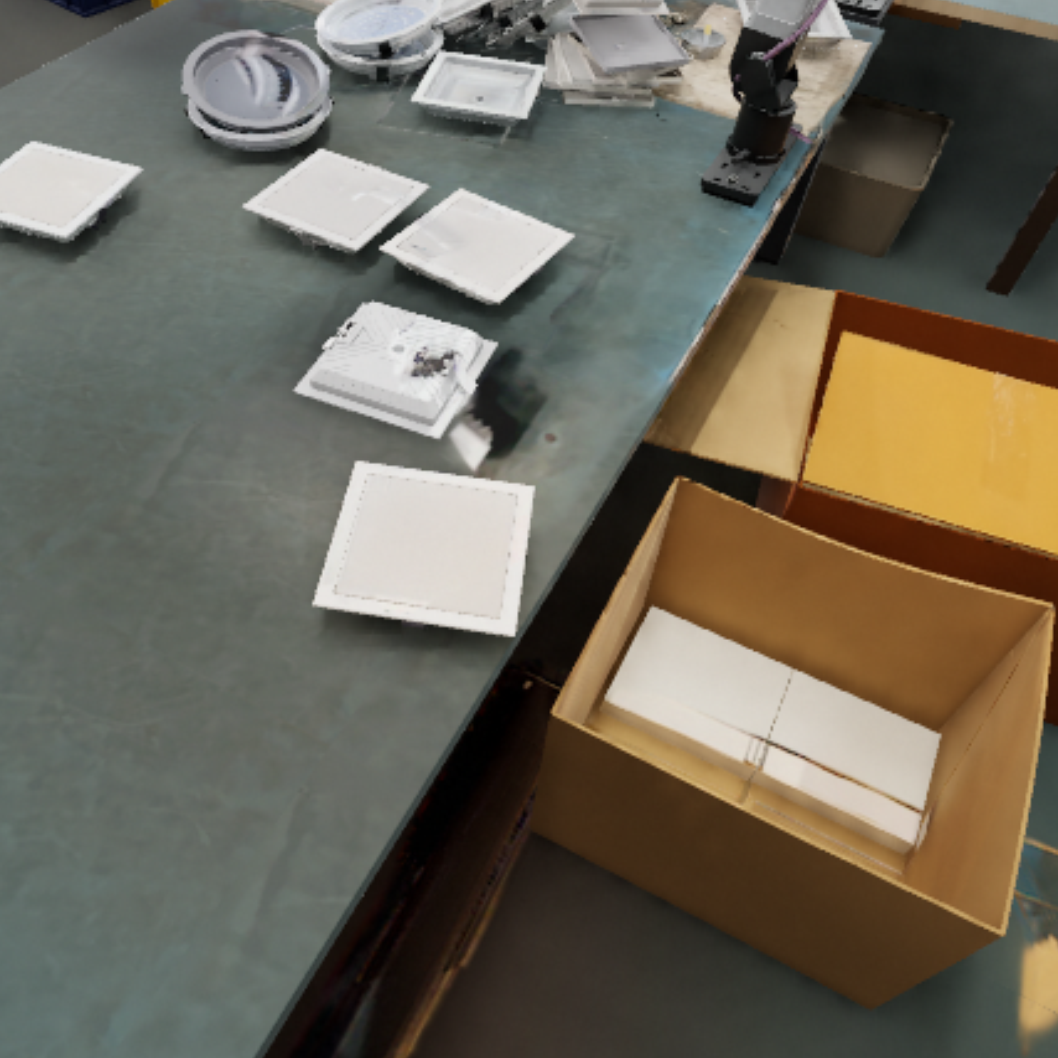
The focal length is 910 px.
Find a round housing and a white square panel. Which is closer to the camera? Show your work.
Round housing: pixel (244, 68), depth ~ 112.4 cm
White square panel: pixel (452, 563), depth ~ 68.0 cm
Depths: 68.0 < 112.4
Closer: white square panel
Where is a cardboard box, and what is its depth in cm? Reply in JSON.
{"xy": [640, 808], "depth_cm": 90.6}
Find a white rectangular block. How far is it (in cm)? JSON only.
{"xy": [749, 692], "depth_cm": 115.9}
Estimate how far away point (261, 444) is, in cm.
79.8
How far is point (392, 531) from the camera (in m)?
0.698
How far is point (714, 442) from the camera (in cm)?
110.9
